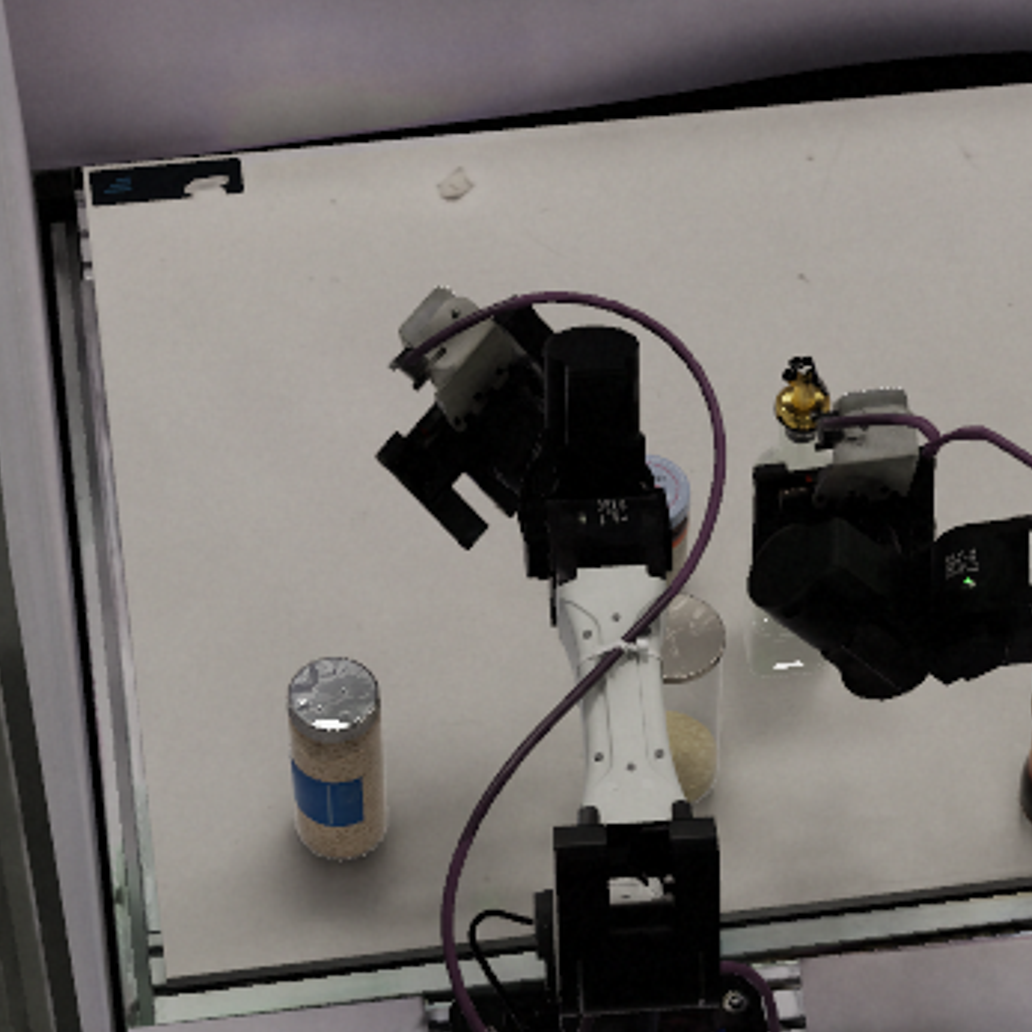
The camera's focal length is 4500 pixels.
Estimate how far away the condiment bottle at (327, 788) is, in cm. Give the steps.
Real span ≈ 5.9 cm
Edges: (295, 790), (386, 785)
Apparent span = √((386 - 295)² + (790 - 785)²) = 91 px
Depth = focal length × real span / apparent span = 4500 × 5.9 / 91 = 291.8 cm
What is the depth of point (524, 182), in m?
3.342
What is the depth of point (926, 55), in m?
3.462
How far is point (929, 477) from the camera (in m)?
2.779
